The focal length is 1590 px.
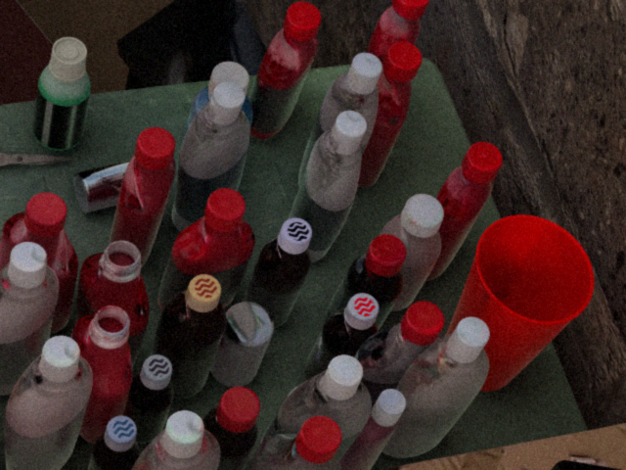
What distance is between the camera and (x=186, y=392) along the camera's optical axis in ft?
4.32

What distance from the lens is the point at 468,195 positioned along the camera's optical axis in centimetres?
135.5

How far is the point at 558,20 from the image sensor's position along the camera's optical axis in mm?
1424

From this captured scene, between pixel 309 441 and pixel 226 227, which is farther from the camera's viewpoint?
pixel 226 227

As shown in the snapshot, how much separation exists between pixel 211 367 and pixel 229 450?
5.29 inches

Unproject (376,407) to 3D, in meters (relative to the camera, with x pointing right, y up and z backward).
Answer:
(0.049, -0.134, -1.232)

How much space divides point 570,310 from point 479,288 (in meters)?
0.09

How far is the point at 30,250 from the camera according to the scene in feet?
3.84

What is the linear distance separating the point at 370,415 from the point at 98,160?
37.0 cm

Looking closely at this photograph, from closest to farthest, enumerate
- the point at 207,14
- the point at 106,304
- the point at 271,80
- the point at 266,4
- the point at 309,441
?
the point at 309,441, the point at 106,304, the point at 271,80, the point at 207,14, the point at 266,4

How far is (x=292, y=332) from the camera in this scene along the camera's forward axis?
54.79 inches

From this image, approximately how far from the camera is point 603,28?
135.0 cm

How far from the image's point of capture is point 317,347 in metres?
1.32

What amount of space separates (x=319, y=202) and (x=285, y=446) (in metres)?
0.24

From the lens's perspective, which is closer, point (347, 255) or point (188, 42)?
point (347, 255)

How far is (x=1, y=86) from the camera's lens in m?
1.99

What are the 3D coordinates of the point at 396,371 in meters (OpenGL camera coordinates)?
(0.066, -0.108, -1.263)
